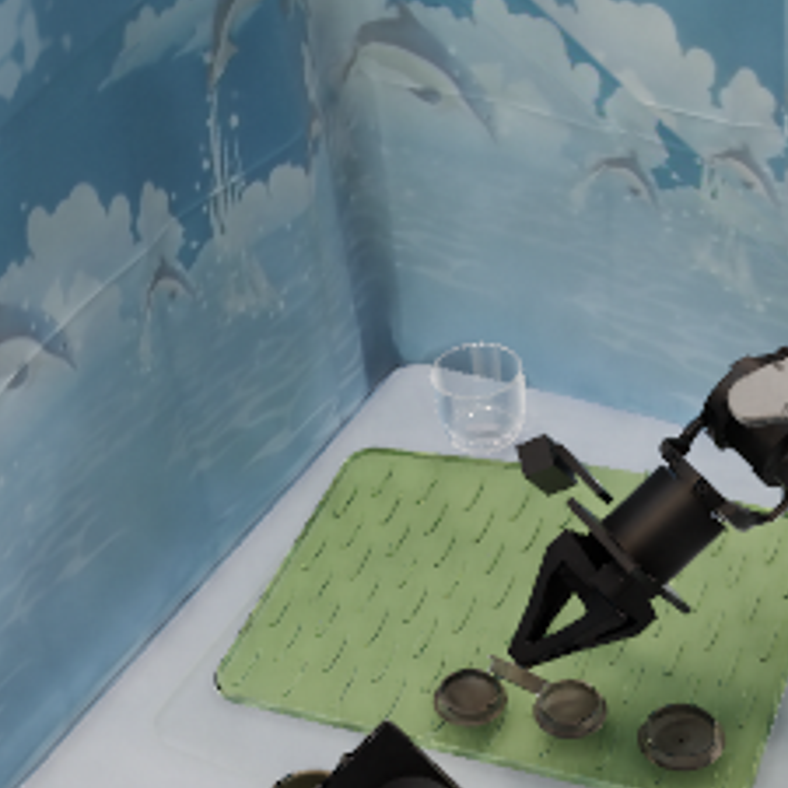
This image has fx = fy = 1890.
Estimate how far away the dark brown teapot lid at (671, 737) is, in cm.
123.8
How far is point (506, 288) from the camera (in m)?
1.628
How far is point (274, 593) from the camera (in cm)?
150.6
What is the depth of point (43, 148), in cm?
128.2
